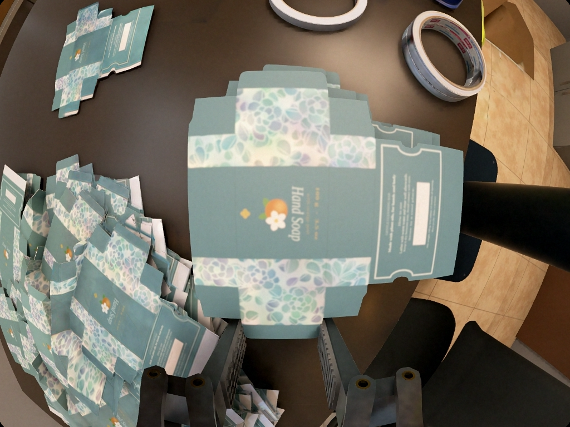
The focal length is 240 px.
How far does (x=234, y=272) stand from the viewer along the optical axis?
127mm

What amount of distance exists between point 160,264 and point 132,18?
261 mm

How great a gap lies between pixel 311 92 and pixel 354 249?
86mm

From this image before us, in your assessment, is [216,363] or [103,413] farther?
[103,413]

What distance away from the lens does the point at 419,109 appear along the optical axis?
7.35 inches

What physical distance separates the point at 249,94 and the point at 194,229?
7.6 cm

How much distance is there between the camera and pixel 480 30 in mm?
169

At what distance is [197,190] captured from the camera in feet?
0.395

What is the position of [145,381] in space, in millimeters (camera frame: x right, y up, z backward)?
(-56, -67, -69)

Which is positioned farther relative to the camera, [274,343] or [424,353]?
[424,353]

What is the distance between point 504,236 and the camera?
0.370 m

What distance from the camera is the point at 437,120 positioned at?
0.616 feet

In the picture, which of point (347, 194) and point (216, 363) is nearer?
point (216, 363)

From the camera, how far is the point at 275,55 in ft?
0.591

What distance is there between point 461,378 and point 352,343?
2.154 ft

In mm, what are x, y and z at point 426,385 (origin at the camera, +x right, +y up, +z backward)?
(469, -570, -567)

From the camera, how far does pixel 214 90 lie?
0.184m

